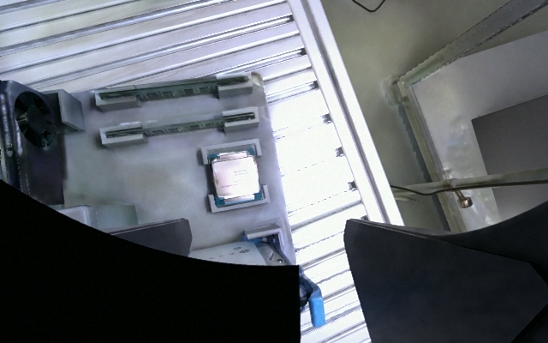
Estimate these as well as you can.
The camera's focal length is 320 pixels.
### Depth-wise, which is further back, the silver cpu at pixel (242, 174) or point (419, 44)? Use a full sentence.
Seen from the camera, of the silver cpu at pixel (242, 174) and point (419, 44) the further one is point (419, 44).

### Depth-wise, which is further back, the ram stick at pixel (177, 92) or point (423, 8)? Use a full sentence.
Seen from the camera, of the ram stick at pixel (177, 92) and point (423, 8) the further one is point (423, 8).

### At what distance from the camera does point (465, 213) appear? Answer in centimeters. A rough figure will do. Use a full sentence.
Relative to the camera, point (465, 213) sits at a depth of 102 centimeters.

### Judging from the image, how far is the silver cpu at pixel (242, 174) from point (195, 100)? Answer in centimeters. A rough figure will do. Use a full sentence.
In the real scene, the silver cpu at pixel (242, 174) and point (195, 100) are separated by 9 centimeters, point to point.

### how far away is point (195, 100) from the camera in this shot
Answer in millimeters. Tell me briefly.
The depth of point (195, 100) is 327 millimeters.

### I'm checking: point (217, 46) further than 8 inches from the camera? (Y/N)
Y.

